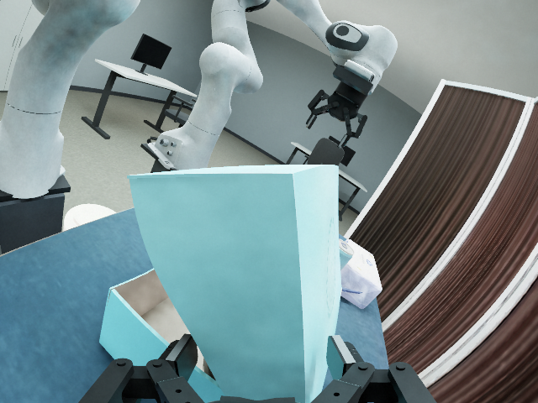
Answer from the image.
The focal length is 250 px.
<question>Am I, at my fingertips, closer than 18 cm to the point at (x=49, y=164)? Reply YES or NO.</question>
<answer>NO.</answer>
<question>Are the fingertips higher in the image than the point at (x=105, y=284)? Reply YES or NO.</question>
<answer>NO.</answer>
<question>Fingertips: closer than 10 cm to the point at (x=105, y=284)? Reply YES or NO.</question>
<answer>NO.</answer>
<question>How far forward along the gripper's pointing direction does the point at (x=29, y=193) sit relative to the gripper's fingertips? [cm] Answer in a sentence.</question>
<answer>Along the tool axis, the point at (x=29, y=193) sits beyond the tool tip by 11.9 cm.</answer>
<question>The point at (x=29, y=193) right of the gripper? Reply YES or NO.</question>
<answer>NO.</answer>
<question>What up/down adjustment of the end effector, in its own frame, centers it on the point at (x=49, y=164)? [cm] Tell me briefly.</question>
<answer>It's 16.8 cm up in the gripper's frame.</answer>
